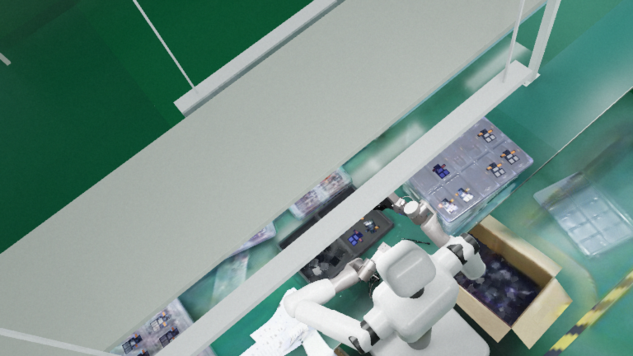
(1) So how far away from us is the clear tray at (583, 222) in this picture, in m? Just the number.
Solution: 2.74
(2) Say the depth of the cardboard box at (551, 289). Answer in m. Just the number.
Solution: 2.39
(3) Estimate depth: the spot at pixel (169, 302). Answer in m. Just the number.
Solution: 1.39
